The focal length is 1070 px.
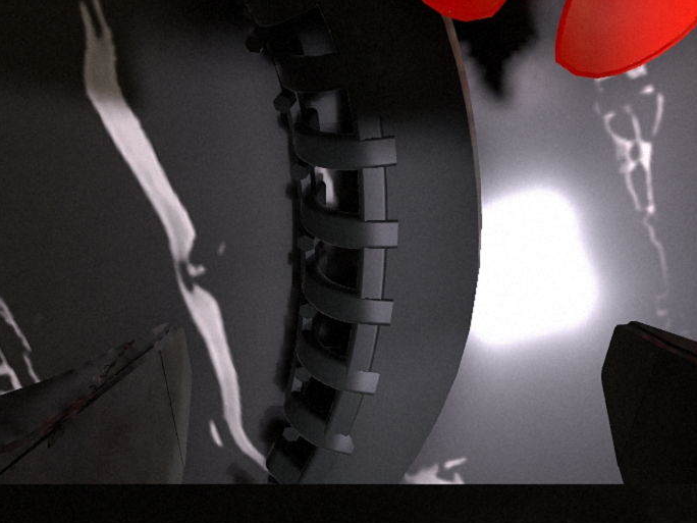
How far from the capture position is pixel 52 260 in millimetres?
194

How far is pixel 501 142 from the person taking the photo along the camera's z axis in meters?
0.19

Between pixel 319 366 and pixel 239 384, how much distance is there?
0.03m

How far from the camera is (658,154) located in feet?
0.61

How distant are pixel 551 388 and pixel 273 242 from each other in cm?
6.2

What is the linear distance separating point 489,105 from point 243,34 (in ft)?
0.14

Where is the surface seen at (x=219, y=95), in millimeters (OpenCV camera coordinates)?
(-22, -28, 181)

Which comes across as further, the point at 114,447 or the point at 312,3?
the point at 312,3

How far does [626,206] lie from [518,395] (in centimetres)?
4.3

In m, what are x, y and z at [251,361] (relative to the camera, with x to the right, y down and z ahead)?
(-0.019, 0.019, 0.204)

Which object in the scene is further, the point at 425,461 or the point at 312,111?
the point at 425,461

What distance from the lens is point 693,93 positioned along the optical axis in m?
0.18

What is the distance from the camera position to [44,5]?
0.17 meters

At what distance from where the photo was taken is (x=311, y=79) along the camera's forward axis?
0.16 metres

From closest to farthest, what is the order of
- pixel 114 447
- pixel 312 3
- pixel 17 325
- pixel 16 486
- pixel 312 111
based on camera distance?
pixel 16 486 → pixel 114 447 → pixel 312 3 → pixel 312 111 → pixel 17 325

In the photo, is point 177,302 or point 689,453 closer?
point 689,453

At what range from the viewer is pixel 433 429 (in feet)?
0.69

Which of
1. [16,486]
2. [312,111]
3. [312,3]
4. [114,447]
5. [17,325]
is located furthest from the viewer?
[17,325]

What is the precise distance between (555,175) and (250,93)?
0.06 m

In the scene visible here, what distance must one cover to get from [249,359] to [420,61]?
0.234ft

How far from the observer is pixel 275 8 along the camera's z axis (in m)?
0.16

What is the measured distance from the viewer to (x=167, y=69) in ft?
0.59

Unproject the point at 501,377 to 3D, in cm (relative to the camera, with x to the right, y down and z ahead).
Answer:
(3.0, 2.2, 20.6)
